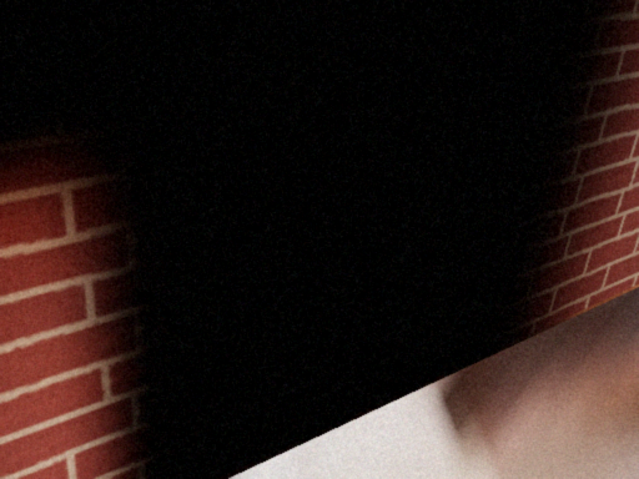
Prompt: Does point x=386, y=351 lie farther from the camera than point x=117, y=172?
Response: Yes.

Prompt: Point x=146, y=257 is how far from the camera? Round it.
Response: Roughly 1.3 metres from the viewpoint.

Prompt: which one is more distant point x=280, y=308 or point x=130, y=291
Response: Point x=280, y=308 is further.

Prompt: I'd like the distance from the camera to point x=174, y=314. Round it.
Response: 1.4 metres.

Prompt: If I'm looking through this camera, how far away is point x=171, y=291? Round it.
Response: 1.4 metres.

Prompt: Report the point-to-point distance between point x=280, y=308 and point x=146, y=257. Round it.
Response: Estimated: 0.4 metres.

